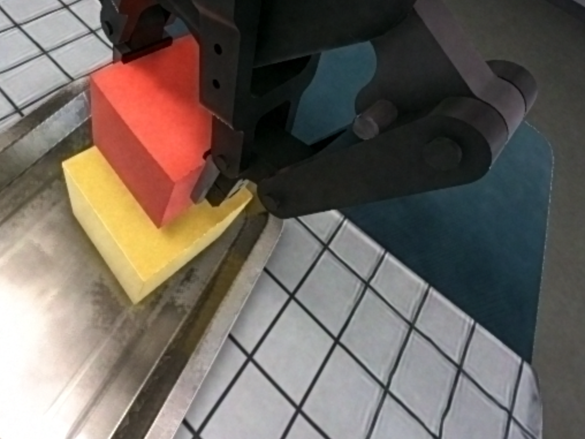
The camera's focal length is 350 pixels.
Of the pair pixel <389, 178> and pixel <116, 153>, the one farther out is pixel <116, 153>.
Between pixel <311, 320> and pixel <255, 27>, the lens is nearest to pixel <255, 27>.
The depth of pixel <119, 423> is 0.190 meters.
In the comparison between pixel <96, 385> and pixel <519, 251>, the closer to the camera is pixel <96, 385>.
